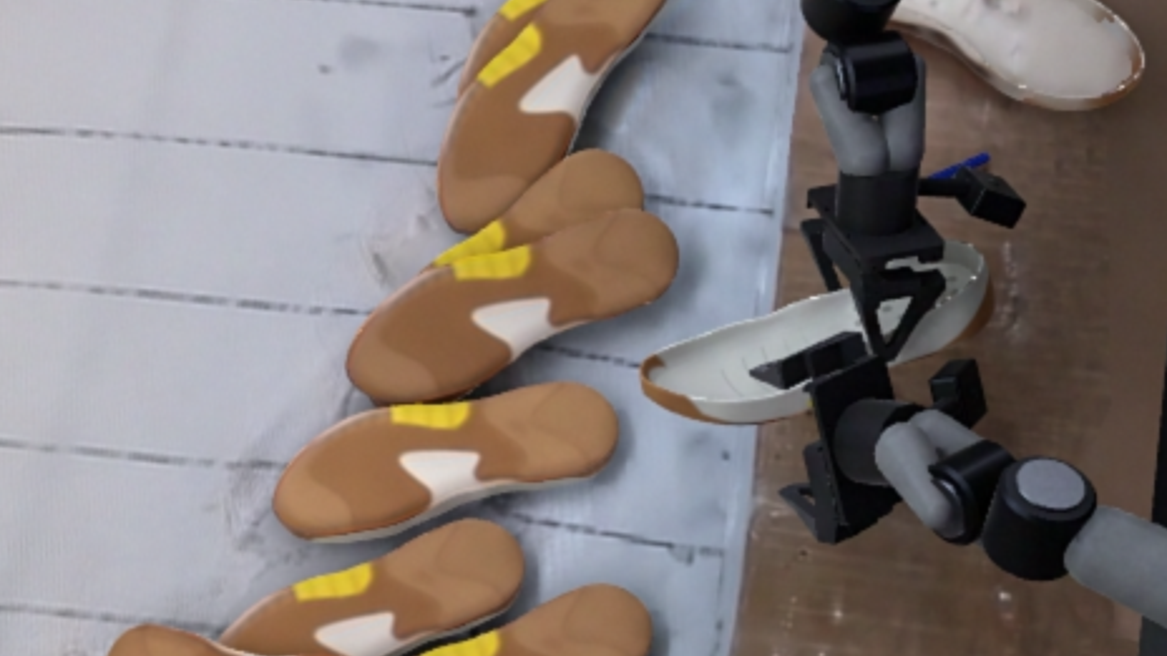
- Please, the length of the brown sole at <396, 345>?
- about 27 cm
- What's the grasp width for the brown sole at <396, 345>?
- about 8 cm
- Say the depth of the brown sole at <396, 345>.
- about 279 cm
